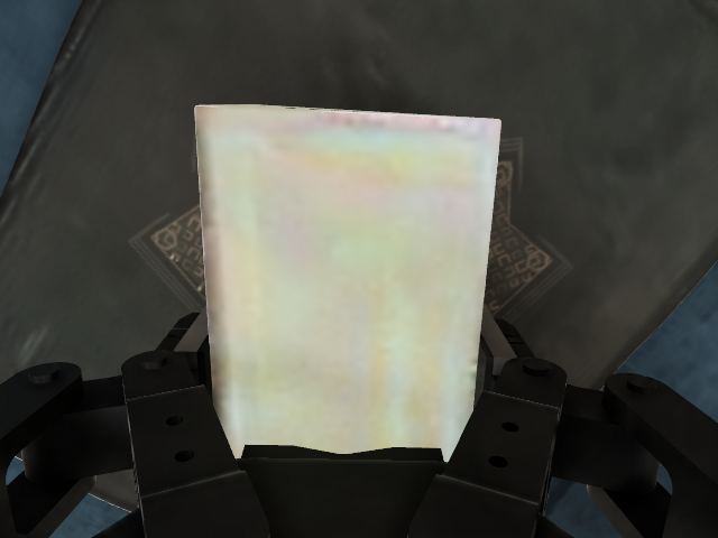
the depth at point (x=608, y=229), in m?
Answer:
roughly 0.197 m
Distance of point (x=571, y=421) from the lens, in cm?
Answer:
roughly 10.5 cm
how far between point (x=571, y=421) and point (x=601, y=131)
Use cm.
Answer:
roughly 11.9 cm
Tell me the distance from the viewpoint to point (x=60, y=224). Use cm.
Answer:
roughly 19.5 cm
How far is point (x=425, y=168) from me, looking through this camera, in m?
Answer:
roughly 0.109 m
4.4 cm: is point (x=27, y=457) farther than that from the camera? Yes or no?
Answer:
yes
